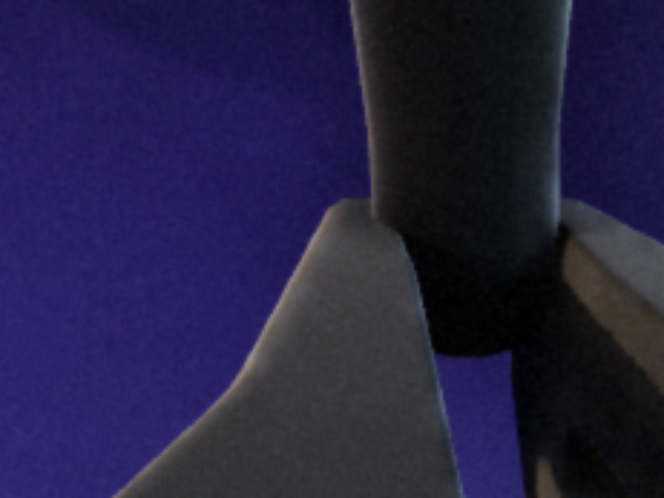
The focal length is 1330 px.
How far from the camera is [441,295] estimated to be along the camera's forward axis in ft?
0.24

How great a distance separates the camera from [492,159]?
0.218 ft

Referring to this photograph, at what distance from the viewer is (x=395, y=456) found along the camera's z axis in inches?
1.68

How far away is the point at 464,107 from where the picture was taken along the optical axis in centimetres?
6.3

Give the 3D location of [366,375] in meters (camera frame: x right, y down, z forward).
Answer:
(0.001, 0.005, 0.050)

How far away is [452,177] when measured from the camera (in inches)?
2.64

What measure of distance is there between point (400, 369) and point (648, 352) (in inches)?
0.57

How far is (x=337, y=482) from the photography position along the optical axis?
4.1 cm

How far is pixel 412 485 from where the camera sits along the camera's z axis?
4.1 cm

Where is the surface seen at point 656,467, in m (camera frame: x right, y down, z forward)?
(0.014, 0.009, 0.059)

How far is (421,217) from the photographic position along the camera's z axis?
70mm

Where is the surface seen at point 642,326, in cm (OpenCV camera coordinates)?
(1.4, 0.3, 6.0)

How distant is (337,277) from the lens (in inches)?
2.49
